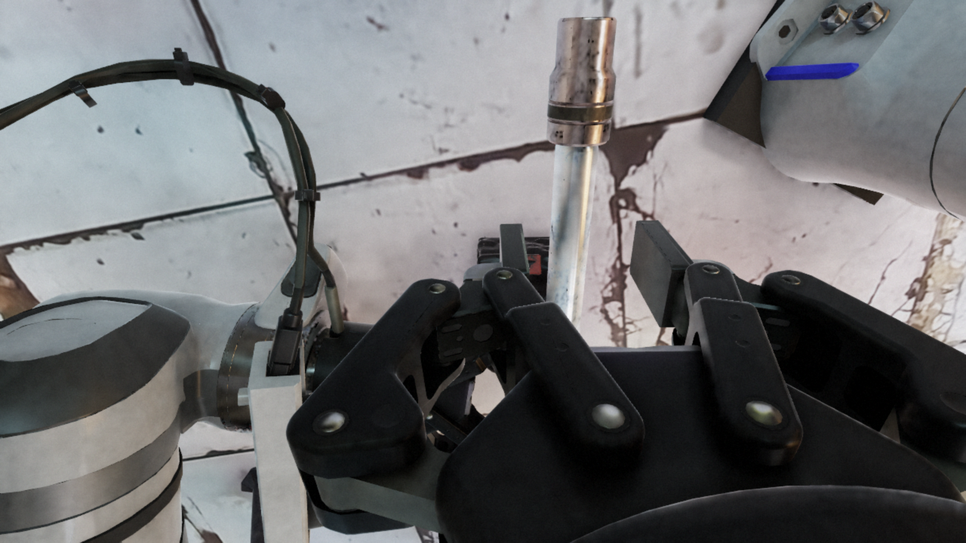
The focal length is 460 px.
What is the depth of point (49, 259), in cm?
43.6
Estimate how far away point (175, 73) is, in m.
0.240
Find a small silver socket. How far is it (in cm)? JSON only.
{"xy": [590, 56], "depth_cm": 14.0}
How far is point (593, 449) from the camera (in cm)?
7.2
